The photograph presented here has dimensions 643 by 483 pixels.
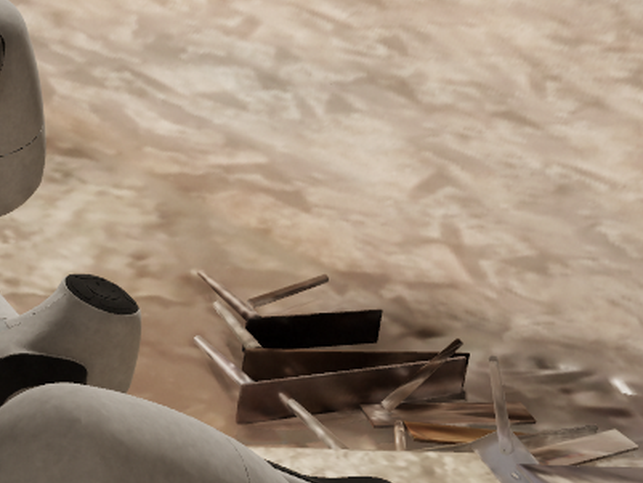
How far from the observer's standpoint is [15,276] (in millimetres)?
2678

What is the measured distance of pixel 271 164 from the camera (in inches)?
124.82

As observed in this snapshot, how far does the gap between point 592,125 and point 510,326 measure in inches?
31.48

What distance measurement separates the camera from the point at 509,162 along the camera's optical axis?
133.83 inches

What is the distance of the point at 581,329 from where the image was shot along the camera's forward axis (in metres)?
2.953

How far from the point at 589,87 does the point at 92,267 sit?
1306 millimetres

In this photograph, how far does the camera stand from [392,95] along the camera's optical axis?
3519 mm

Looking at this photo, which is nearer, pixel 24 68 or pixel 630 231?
pixel 24 68

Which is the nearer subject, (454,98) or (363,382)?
(363,382)

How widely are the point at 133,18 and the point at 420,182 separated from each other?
1.955ft

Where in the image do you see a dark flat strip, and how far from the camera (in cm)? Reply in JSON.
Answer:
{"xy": [291, 328], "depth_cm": 269.9}

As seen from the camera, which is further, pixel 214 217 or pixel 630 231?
pixel 630 231

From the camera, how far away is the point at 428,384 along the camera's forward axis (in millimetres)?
2681

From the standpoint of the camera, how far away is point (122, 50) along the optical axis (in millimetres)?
3404

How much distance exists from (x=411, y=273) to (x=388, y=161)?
353 mm

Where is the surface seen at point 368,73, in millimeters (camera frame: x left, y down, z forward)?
(-76, -274, 3578)

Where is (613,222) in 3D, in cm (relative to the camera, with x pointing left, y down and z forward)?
(-44.0, -2.9, 330.2)

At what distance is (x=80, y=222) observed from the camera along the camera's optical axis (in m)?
2.850
